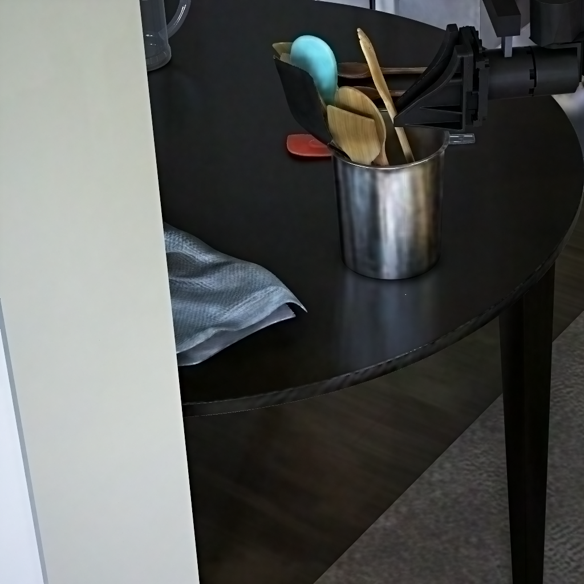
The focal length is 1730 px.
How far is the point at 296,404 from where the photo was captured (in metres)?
3.088

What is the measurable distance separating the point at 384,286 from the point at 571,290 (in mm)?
1386

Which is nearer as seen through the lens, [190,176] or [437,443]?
[190,176]

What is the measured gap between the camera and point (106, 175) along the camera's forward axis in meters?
1.041

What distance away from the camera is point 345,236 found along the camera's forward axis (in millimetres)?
2038

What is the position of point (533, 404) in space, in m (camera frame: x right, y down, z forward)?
(0.335, 0.156, 2.397)

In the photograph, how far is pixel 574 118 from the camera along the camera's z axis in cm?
361.3

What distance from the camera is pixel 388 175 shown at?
1955 millimetres

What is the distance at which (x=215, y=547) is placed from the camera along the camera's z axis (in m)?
2.785

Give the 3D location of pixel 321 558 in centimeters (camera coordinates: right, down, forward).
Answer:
(4.7, 42.4, 275.2)

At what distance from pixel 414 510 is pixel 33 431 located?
1832 mm

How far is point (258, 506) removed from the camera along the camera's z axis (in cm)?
286.2

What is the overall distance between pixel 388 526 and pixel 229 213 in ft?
2.687

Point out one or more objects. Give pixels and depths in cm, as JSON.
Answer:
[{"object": "black spatula", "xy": [307, 100], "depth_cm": 190.8}, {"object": "wooden spatula", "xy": [366, 146], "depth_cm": 190.5}]

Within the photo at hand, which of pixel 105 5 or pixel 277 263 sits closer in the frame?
pixel 105 5

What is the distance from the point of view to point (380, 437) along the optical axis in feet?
9.839

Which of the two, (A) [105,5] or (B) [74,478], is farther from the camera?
(B) [74,478]

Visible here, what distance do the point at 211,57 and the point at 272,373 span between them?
0.797 metres
